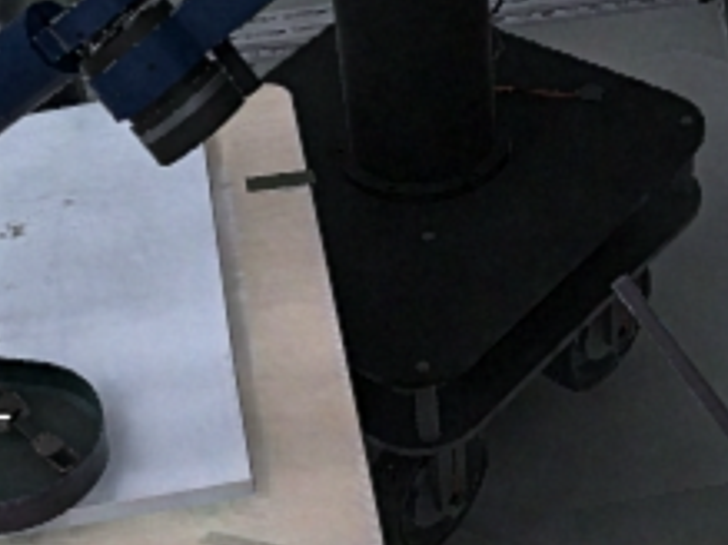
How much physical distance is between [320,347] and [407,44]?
0.465 meters

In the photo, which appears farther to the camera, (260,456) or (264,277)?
(264,277)

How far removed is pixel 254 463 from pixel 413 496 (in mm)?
617

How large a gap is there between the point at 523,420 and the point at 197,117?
125.8 centimetres

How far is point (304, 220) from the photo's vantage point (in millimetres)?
1535

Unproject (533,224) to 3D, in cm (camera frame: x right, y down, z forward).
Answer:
(17.3, -4.9, 184.8)

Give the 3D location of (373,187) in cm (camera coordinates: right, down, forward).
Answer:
(1.0, -9.0, 189.8)

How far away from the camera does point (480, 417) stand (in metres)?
1.784

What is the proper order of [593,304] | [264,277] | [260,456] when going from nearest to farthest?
[260,456], [264,277], [593,304]

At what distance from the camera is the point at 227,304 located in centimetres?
146.4

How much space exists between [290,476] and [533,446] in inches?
34.06

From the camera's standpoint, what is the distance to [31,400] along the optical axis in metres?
1.366

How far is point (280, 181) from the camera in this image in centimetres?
157.5

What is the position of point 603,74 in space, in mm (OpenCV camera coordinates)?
(266, -220, 2026)

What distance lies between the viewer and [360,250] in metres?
1.842

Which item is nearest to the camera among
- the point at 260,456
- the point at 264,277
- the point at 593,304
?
the point at 260,456

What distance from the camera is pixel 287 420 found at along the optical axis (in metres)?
1.359

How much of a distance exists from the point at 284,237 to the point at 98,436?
0.279 metres

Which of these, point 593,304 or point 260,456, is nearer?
point 260,456

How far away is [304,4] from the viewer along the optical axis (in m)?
2.896

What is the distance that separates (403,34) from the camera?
176.9 cm

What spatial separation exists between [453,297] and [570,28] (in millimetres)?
1095
